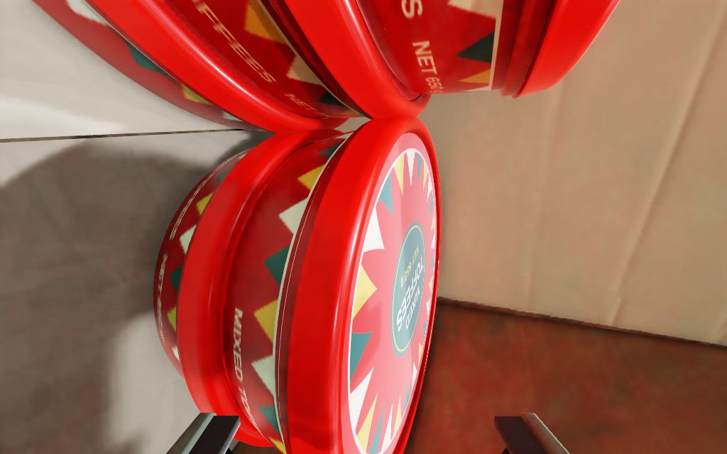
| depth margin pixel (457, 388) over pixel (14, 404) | 12 centimeters. |
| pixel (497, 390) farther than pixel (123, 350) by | 8 centimeters. |
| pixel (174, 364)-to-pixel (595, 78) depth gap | 5 centimeters. |
